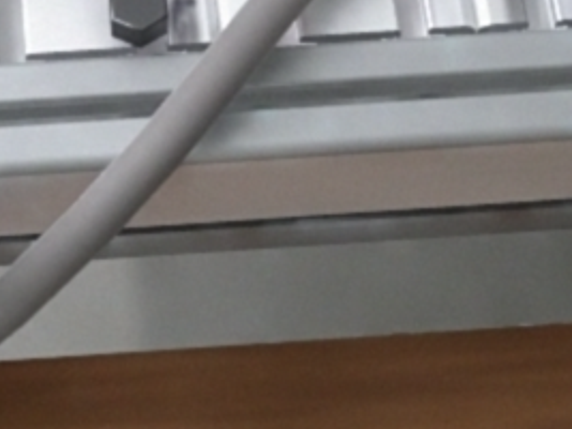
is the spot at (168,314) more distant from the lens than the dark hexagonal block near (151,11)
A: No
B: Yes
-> B
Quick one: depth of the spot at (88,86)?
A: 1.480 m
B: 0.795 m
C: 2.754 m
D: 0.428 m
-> B
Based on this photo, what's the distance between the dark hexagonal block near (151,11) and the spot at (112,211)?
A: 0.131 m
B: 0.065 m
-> B
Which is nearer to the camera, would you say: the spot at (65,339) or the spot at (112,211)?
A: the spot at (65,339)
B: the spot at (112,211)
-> B
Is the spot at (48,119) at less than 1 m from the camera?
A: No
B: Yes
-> B
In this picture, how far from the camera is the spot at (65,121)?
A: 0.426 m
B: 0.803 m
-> B
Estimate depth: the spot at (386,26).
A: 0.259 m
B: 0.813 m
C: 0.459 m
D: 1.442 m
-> B
